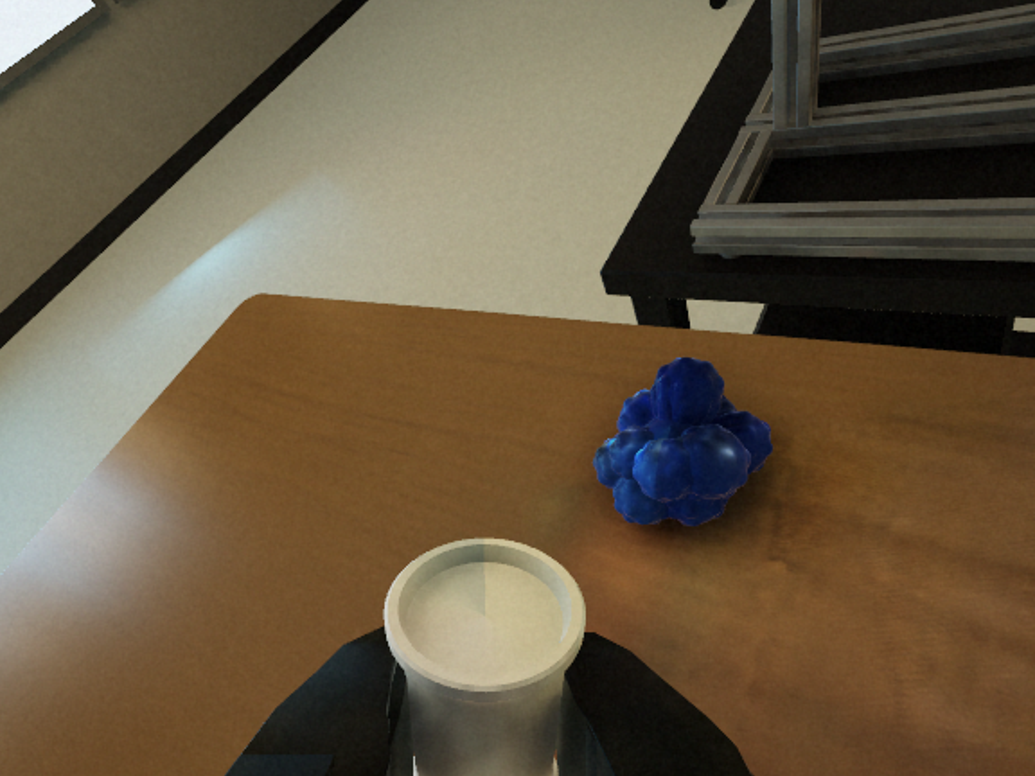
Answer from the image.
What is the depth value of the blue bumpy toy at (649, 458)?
In camera coordinates, the blue bumpy toy at (649, 458) has a depth of 15.3 centimeters.
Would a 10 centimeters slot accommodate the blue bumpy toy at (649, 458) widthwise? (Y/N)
Y
